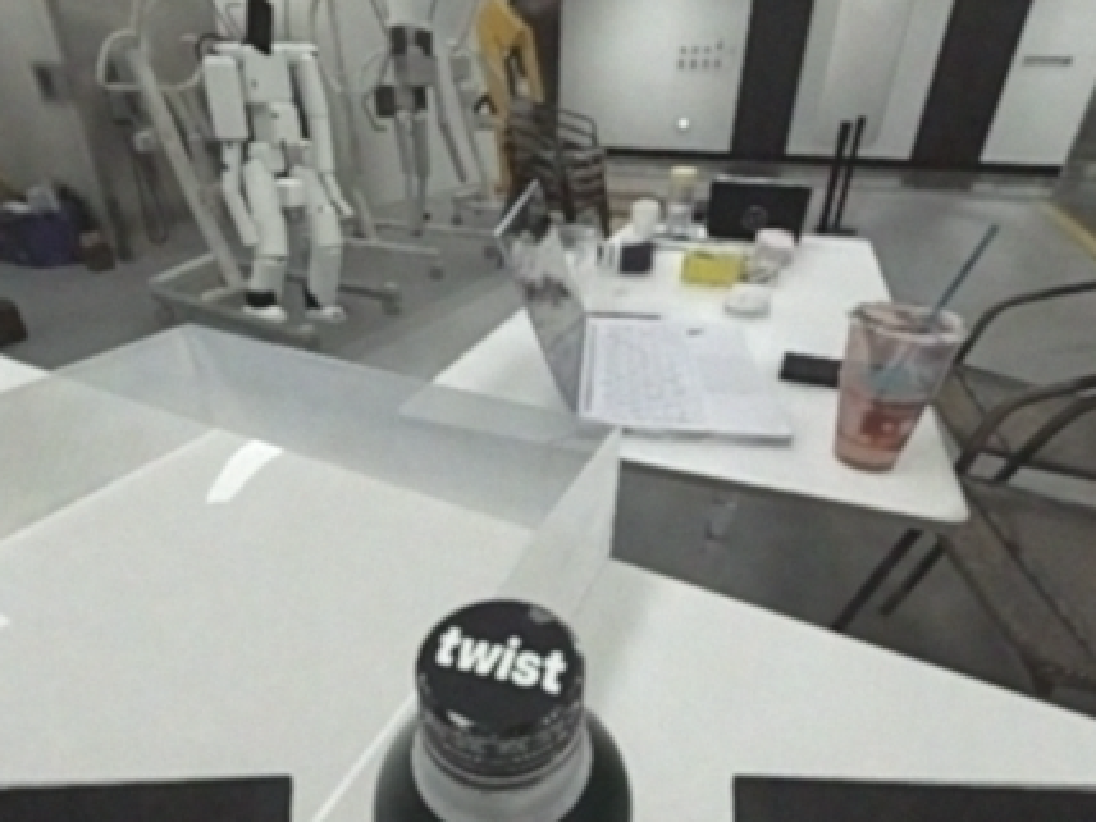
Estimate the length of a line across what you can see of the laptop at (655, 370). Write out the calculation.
Actual size ≈ 32.5 cm
Endpoints: (507, 265), (754, 440)
Size in pixels = √((754 − 507)² + (440 − 265)²) = 303 px
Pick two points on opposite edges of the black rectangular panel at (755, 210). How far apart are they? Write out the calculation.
Actual size ≈ 23.0 cm
Endpoints: (707, 207), (808, 214)
Size in pixels = √((808 − 707)² + (214 − 207)²) = 101 px
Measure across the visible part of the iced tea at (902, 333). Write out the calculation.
Actual size ≈ 10.0 cm
Endpoints: (850, 304), (949, 360)
Size in pixels = √((949 − 850)² + (360 − 304)²) = 114 px
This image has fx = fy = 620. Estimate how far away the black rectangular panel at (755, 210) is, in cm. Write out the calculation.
Depth = focal length × actual size / size in pixels = 620 × 23.0 / 101 = 141.2 cm
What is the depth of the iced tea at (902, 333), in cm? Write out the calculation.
Depth = focal length × actual size / size in pixels = 620 × 10.0 / 114 = 54.4 cm
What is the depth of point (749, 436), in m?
0.68
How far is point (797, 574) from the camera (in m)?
1.48
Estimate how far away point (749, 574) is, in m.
1.48
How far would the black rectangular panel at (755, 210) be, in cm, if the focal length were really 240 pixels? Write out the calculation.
Depth = focal length × actual size / size in pixels = 240 × 23.0 / 101 = 54.7 cm
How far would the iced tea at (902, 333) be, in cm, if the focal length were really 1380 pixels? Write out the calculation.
Depth = focal length × actual size / size in pixels = 1380 × 10.0 / 114 = 121.1 cm
